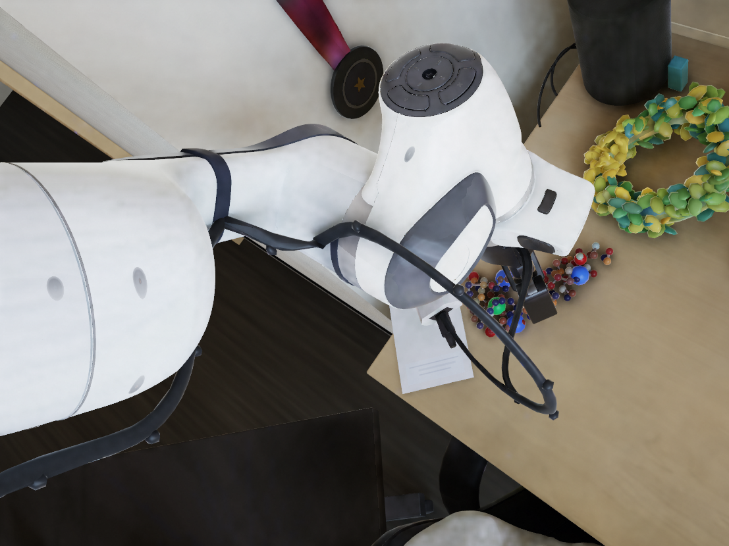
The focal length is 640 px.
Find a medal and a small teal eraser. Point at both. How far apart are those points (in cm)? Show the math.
Medal: pixel (359, 79), depth: about 69.0 cm
Small teal eraser: pixel (677, 75), depth: about 75.8 cm
Difference in the image plane: about 36.9 cm
Depth difference = 75.8 - 69.0 = 6.8 cm
Distance = sqrt(difference in the image plane^2 + depth difference^2) = sqrt(36.9^2 + 6.8^2) = 37.5 cm
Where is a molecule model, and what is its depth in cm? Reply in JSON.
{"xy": [574, 273], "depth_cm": 73.0}
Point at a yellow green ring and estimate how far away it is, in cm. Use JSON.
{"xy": [639, 213], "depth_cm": 71.1}
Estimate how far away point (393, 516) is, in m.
1.405
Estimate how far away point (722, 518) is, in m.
0.621
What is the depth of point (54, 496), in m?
0.946
